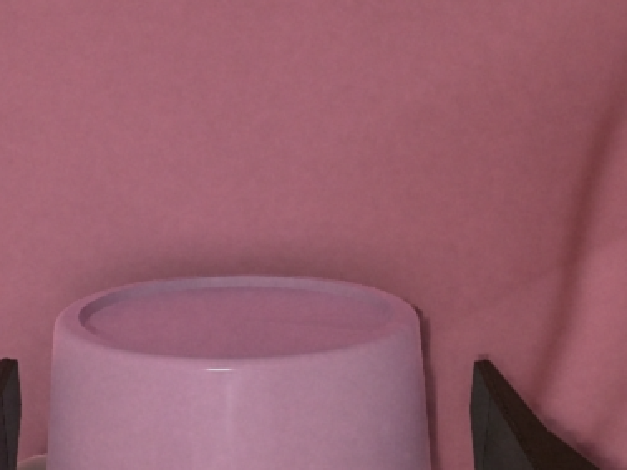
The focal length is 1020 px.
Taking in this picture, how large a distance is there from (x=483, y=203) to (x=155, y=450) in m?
0.098

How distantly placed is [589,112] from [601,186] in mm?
16

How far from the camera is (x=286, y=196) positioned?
0.721 feet

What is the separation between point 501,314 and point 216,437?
9.4cm

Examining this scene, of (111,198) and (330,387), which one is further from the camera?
(111,198)

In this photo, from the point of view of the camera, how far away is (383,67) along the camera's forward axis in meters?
0.215

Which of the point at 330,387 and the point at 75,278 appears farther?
the point at 75,278

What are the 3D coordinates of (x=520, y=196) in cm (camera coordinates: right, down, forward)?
(4.4, -0.8, 22.3)

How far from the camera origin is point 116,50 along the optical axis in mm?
210

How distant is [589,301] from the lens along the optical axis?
23.0 cm

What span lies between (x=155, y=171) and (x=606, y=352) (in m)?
0.109

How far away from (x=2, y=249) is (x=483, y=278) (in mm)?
106

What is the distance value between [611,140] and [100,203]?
110mm

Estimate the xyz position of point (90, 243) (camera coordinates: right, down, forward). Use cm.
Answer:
(-4.9, 0.2, 22.0)

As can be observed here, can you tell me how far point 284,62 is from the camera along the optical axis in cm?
21.3

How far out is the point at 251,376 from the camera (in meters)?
0.156

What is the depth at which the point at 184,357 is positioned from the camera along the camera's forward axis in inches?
6.19

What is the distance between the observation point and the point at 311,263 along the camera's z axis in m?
0.224

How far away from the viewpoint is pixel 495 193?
0.730 feet

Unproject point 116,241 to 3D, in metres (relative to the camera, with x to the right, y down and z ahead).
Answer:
(-0.043, 0.001, 0.220)

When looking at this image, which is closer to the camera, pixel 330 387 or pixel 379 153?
pixel 330 387
